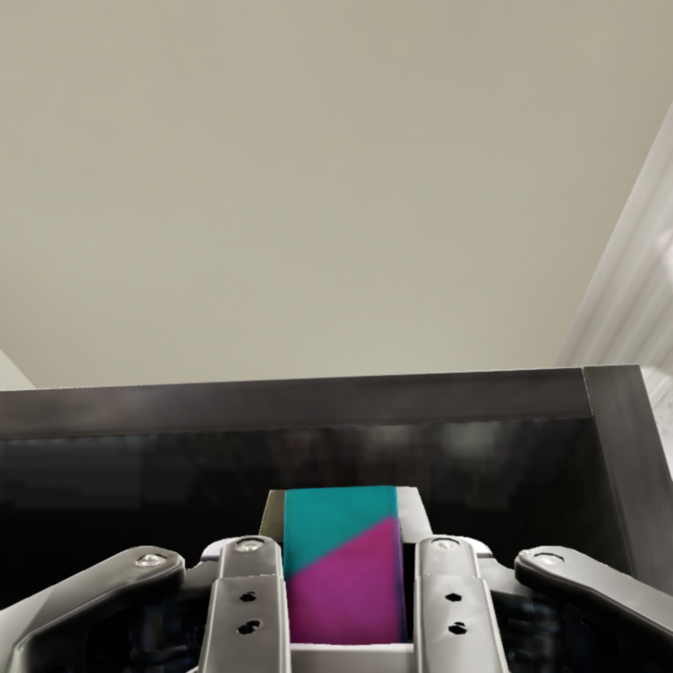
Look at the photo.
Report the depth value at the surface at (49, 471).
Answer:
36.1 cm
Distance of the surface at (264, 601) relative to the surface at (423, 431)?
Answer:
22.9 cm
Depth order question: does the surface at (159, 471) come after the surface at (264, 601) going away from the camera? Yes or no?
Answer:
yes
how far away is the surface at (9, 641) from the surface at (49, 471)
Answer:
28.2 cm
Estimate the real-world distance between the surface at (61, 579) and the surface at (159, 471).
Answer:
27.9 cm
